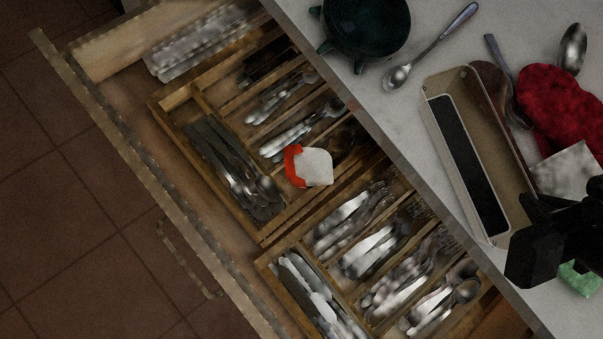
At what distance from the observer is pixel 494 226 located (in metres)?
0.531

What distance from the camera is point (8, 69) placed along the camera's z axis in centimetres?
137.4

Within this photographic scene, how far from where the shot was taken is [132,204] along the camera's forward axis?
4.401ft

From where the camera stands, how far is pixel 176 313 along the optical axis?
1285mm

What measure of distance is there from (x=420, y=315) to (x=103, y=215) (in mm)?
1055

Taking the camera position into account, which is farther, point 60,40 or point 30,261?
point 60,40

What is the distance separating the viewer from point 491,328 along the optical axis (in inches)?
27.00

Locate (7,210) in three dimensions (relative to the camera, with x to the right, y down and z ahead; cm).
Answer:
(-91.3, 12.9, 126.7)

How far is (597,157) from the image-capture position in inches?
21.87

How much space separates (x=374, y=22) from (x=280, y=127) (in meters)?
0.257

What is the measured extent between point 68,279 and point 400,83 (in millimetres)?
1183

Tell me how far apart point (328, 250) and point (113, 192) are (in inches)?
36.66

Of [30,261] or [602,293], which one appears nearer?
[602,293]

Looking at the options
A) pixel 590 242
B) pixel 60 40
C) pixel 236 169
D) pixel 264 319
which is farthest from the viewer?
pixel 60 40

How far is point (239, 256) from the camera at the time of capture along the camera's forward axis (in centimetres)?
67.6

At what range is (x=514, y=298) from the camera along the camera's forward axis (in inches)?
21.46

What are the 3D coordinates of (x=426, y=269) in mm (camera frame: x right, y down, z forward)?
(215, 171, 701)

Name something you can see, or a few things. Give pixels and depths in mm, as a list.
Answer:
- rectangular holder [471, 126]: 548 mm
- silverware knife [321, 289]: 657 mm
- silverware utensil [355, 268]: 680 mm
- dark green round dish [355, 37]: 551 mm
- metal spoon [574, 56]: 631 mm
- metal utensil [393, 79]: 574 mm
